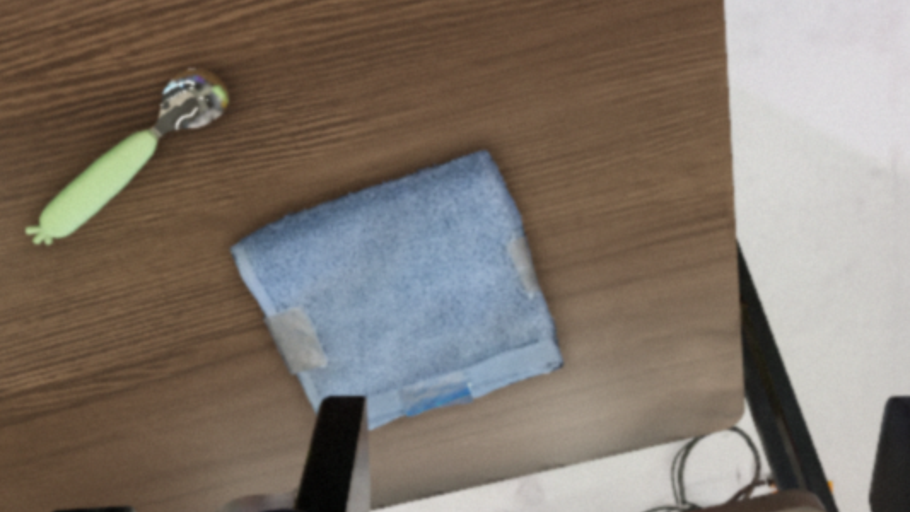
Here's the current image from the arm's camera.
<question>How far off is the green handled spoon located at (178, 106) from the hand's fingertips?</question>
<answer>16.6 inches</answer>
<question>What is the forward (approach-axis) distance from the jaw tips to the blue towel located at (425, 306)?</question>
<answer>16.6 inches</answer>
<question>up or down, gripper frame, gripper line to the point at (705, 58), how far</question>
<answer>0.4 inches up</answer>
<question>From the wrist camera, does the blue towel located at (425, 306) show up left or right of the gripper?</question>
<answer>left</answer>
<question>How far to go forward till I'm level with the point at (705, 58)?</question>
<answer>16.5 inches</answer>
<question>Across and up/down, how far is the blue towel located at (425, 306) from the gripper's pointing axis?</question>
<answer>1.5 inches left, 5.6 inches down</answer>
